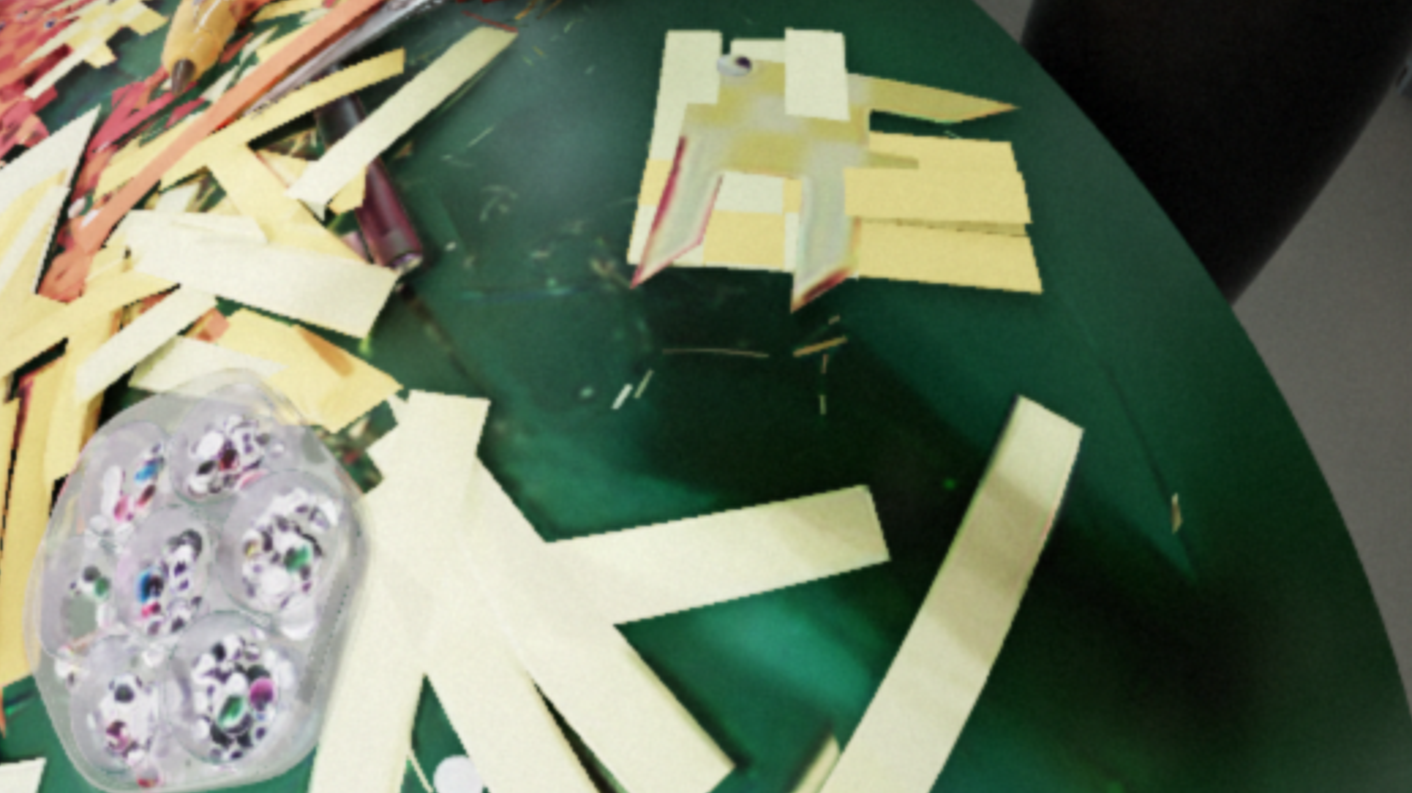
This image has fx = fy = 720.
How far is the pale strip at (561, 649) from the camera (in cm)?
13.8
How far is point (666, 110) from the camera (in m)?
0.199
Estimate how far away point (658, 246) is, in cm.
17.4
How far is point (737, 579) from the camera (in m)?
0.138
